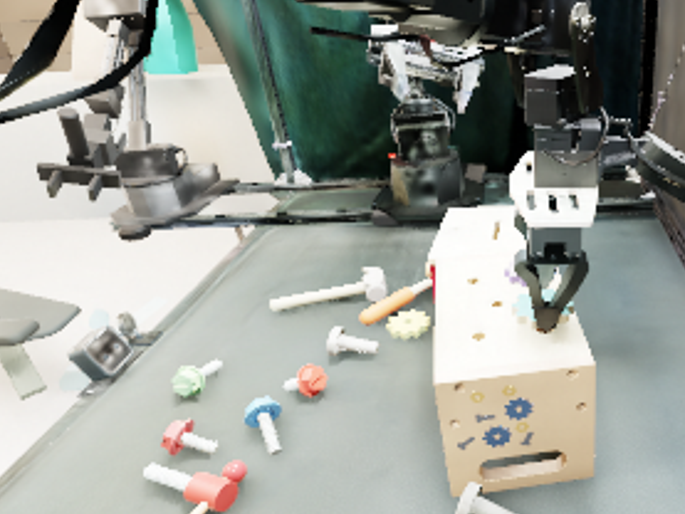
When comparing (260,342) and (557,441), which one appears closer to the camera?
(557,441)

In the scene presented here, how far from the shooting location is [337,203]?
3.840 ft

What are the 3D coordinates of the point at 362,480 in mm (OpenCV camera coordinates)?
(25, 203, 524)

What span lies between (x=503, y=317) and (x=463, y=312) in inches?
1.51

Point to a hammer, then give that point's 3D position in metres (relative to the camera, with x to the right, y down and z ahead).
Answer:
(374,282), at (0.054, 0.036, 0.797)

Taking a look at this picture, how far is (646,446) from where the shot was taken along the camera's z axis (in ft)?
1.505

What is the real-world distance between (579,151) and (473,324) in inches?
7.41

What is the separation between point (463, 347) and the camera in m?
0.454

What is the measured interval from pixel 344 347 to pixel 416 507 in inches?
9.53

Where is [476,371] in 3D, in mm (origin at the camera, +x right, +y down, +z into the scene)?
(106, 90, 422)

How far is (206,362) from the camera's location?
2.482 feet

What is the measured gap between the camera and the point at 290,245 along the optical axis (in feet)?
3.352

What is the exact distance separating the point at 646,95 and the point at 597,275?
17.94 inches

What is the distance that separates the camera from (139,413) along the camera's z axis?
695 millimetres

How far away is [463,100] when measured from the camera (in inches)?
26.19

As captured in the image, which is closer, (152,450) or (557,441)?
(557,441)

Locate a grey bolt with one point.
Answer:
(471, 497)

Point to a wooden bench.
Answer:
[510, 379]

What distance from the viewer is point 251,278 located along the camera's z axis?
0.939 metres

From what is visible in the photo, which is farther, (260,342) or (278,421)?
(260,342)
